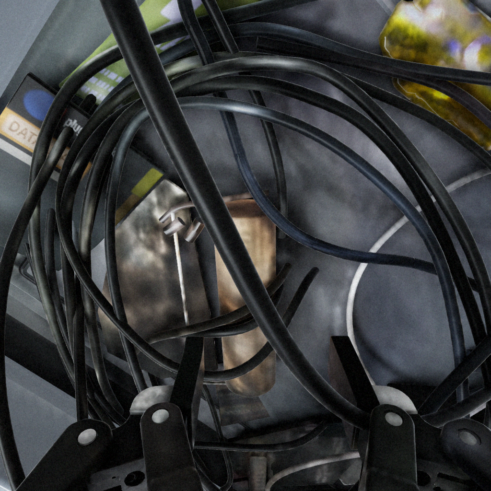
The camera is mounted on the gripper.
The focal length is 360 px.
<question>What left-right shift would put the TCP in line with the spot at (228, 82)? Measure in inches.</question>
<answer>0.6 inches left</answer>
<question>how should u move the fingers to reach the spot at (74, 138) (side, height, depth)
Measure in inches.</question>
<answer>3.7 inches left, 3.1 inches up and 2.3 inches forward</answer>
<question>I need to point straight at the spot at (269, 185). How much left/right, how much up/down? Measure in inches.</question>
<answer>0.2 inches right and 2.1 inches up</answer>
